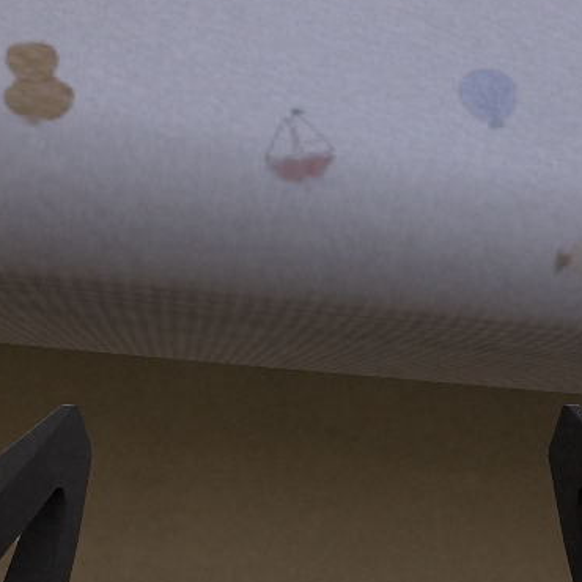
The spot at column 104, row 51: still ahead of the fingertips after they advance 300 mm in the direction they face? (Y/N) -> N
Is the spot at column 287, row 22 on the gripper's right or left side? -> The lateral correction needed for the spot at column 287, row 22 is to the left.
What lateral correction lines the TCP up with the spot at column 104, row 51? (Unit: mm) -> Laterally, the spot at column 104, row 51 lies away from the gripper tips by 70 mm left.
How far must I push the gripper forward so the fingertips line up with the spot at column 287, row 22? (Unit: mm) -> Depth-wise, along the approach, the spot at column 287, row 22 lies in front of the fingers by 165 mm.
